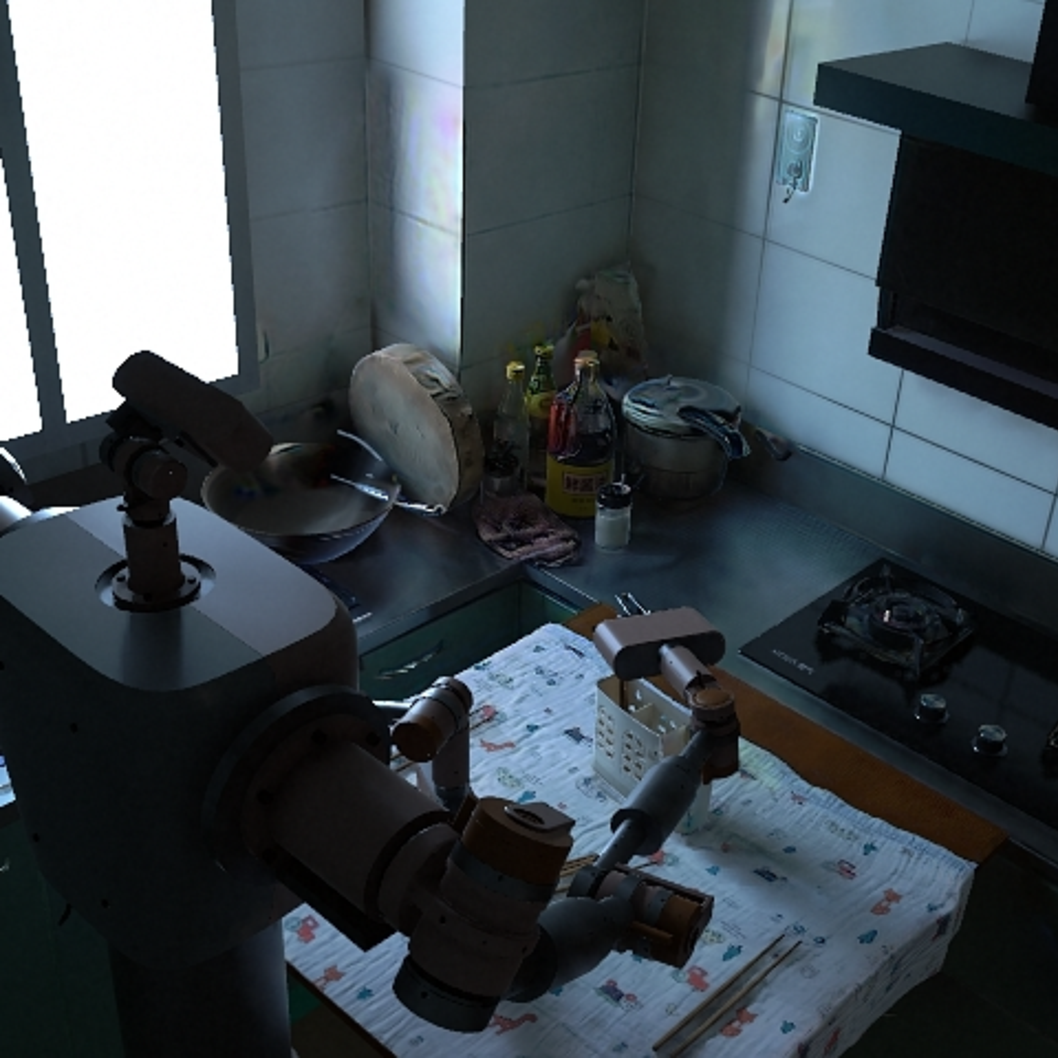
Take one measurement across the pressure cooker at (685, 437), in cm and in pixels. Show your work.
Physical span ~ 24.0 cm
Edge pixels: (685, 377), (685, 500)
Span in pixels = 500 - 377 = 123 px
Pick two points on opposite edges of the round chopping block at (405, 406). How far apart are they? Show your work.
Physical span ~ 30.5 cm
Edge pixels: (367, 355), (471, 496)
Span in pixels = sqrt((471 - 367)**2 + (496 - 355)**2) = 175 px
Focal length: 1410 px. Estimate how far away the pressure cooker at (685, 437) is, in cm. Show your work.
Depth = focal length * physical span / span in pixels = 1410 * 24.0 / 123 = 275.1 cm
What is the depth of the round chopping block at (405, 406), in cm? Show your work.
Depth = focal length * physical span / span in pixels = 1410 * 30.5 / 175 = 245.7 cm
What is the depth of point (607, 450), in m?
2.545
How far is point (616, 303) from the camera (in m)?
2.727
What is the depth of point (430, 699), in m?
1.545
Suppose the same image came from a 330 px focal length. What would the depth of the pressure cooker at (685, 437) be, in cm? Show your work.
Depth = focal length * physical span / span in pixels = 330 * 24.0 / 123 = 64.4 cm
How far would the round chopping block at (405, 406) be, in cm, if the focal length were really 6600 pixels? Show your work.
Depth = focal length * physical span / span in pixels = 6600 * 30.5 / 175 = 1150.3 cm
